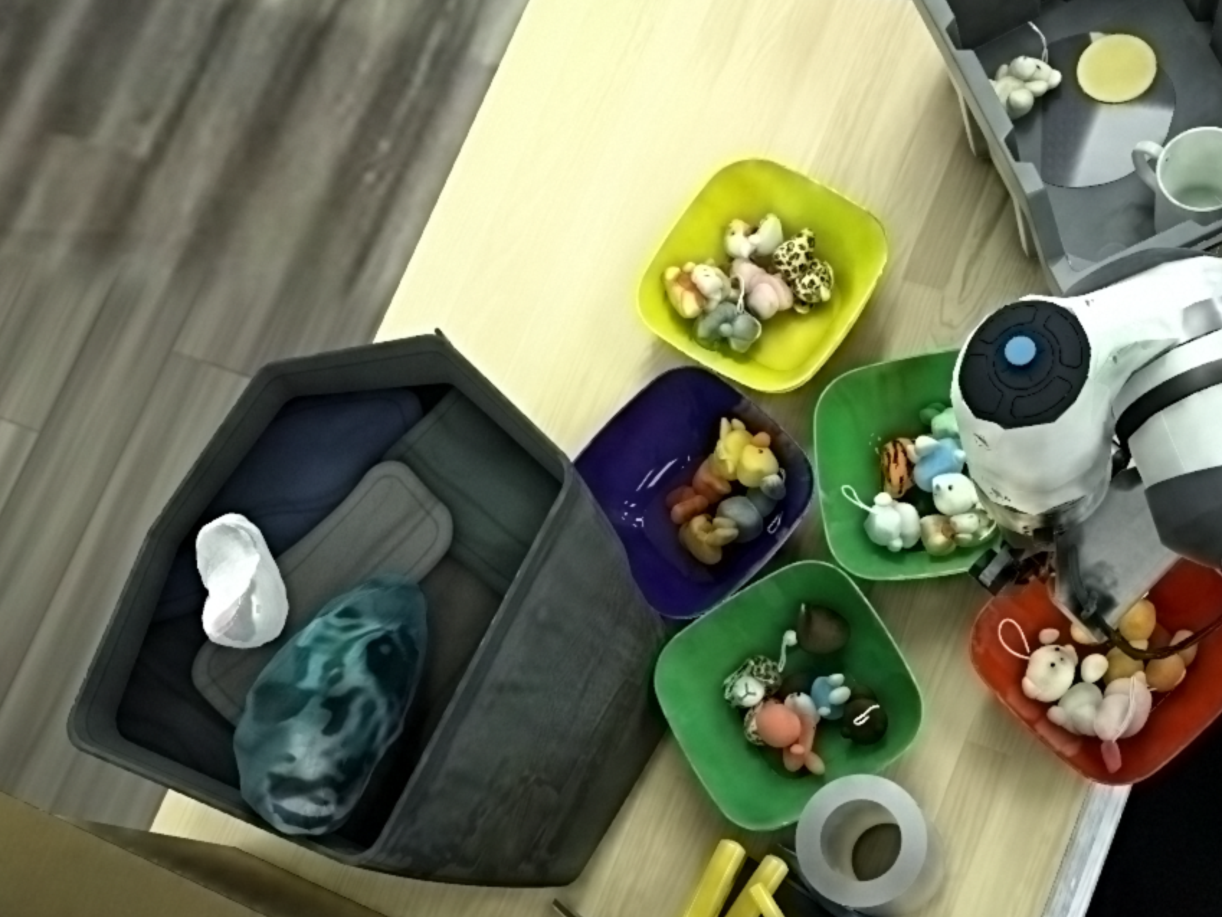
The longest visible dimension of the teal cloth at (304, 755) is 7.8 inches.
The teal cloth at (304, 755) has a width of 4.2 inches.
